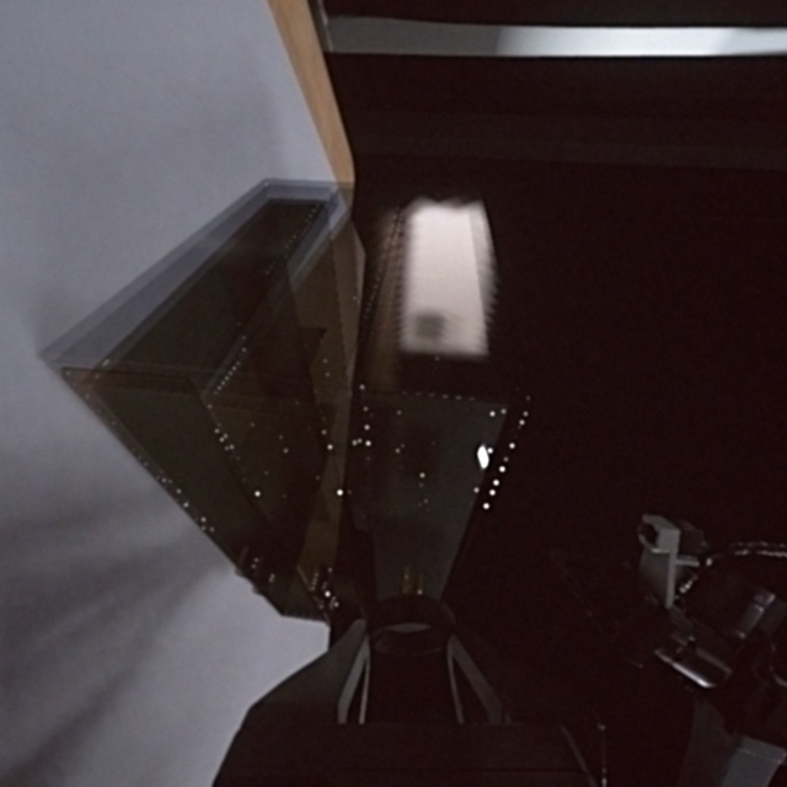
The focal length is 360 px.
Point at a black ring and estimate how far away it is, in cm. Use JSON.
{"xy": [401, 644], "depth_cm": 15.6}
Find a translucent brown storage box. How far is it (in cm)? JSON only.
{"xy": [357, 336], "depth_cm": 8.1}
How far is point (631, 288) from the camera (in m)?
1.152
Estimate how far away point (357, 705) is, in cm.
12.1
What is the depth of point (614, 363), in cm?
112.5
